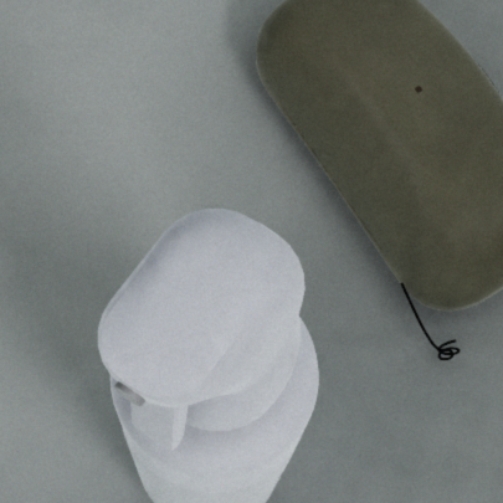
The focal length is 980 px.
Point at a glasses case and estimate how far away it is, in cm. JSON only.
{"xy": [467, 241], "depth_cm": 40.7}
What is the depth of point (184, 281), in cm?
20.0
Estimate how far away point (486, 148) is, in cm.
40.7
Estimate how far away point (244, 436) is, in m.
0.271
